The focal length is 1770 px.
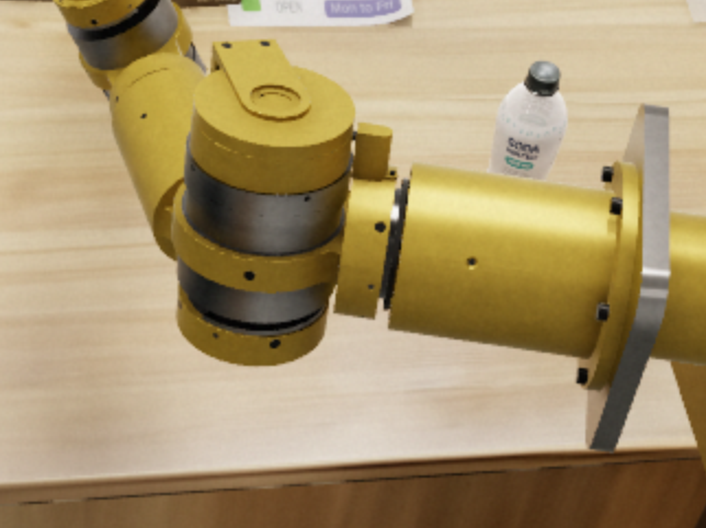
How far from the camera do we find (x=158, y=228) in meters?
1.159

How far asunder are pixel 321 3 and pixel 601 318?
1051mm

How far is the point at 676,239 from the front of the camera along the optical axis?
102.3 centimetres

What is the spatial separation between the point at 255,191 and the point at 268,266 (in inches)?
1.87

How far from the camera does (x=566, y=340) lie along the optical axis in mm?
1029

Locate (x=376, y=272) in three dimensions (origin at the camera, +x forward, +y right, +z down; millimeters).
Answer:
(1017, 13, 5)

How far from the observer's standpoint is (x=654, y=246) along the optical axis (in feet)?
3.179

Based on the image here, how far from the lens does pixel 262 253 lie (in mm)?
1016

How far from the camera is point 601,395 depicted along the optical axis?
1.039 metres

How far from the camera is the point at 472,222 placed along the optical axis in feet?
3.320

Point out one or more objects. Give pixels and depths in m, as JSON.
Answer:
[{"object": "drink bottle", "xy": [529, 130], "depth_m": 1.657}]

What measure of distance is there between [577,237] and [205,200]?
21.4cm

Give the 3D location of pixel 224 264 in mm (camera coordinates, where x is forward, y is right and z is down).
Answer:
(1017, -73, 0)

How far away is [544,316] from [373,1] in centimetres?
103.3

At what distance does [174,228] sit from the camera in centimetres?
104.4
